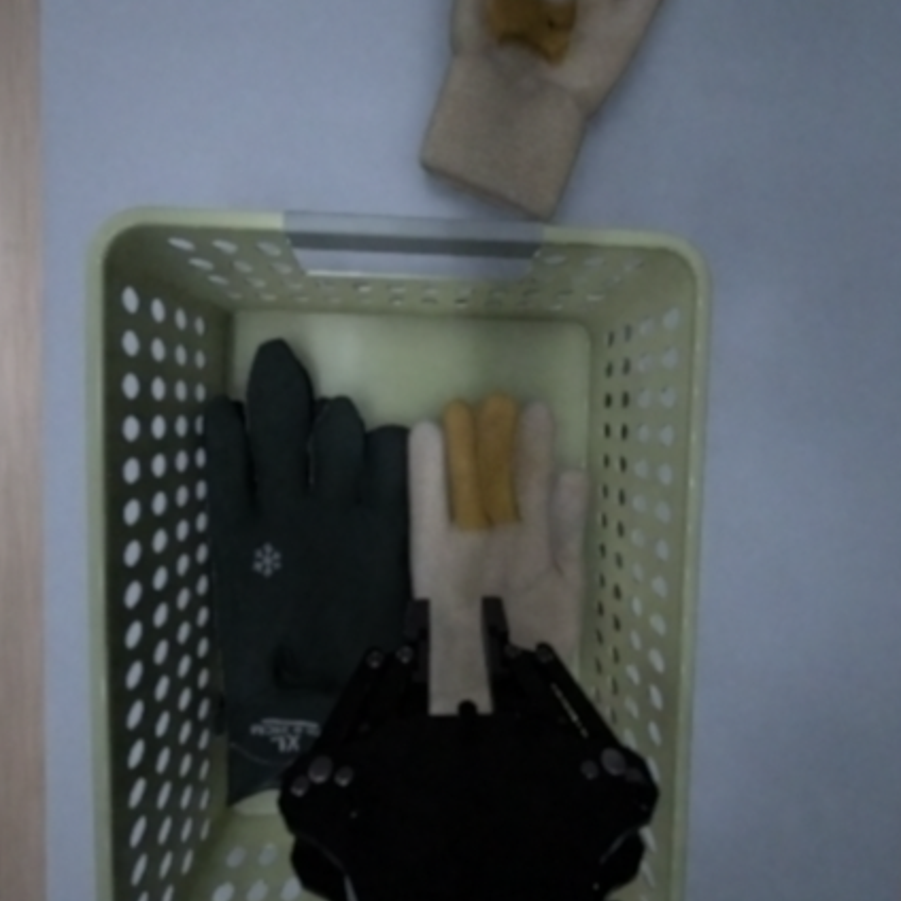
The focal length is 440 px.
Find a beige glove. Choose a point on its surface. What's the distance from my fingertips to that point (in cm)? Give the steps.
Where the fingertips would meet: at (455, 611), depth ≈ 17.5 cm
Beige glove: at (511, 83), depth ≈ 20.4 cm
Ahead = object depth − fingertip depth = 20.4 − 17.5 = 2.9 cm
Right of the fingertips ≈ 2.7 cm
Down from the fingertips ≈ -23.3 cm
Straight-line distance = √(ahead² + right² + down²) = √(2.9² + 2.7² + (-23.3)²) = 23.6 cm
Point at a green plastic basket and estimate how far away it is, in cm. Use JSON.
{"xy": [500, 341], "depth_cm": 22.6}
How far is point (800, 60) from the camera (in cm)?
23.4
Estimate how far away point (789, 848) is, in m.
0.259
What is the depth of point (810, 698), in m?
0.255
